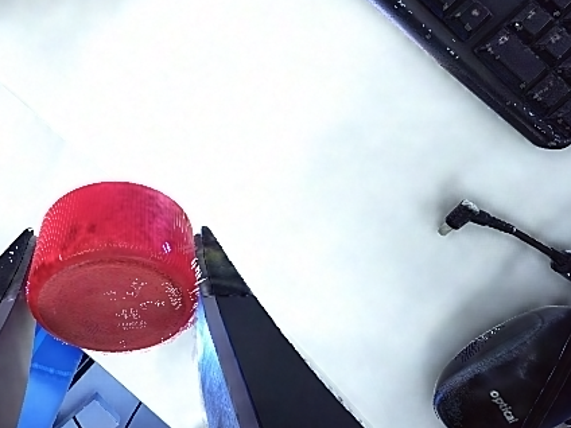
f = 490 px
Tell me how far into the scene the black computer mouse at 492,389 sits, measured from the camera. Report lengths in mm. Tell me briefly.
That's 342 millimeters.

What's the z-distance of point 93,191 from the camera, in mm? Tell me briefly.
It's roughly 85 millimeters from the lens.

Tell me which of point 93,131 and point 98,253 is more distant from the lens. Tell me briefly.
The farther one is point 93,131.

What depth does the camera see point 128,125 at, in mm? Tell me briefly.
It's 294 millimeters away.

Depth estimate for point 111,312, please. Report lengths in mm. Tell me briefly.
Looks like 87 millimeters.

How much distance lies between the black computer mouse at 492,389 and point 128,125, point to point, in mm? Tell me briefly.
266 millimeters

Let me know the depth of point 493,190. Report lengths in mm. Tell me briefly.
It's about 352 millimeters away.

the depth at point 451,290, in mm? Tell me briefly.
Depth: 362 millimeters.

